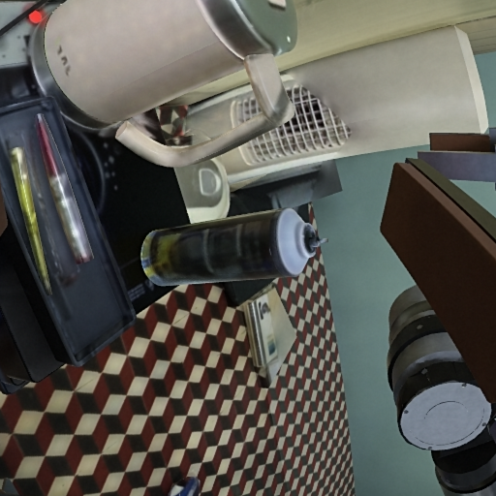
Measured along the approach axis, the fingertips are short of the yellow screwdriver by 11 inches.
With respect to the gripper tips, the lateral displacement of the spray can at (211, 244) is 1 inch to the right.
The lateral correction needed for the spot at (33, 173) is to the left.
From where the picture was taken, the spray can is about 18 inches away.
Measured from the fingertips, the spot at (68, 320) is 14 inches away.
The lateral correction needed for the yellow screwdriver is to the left.
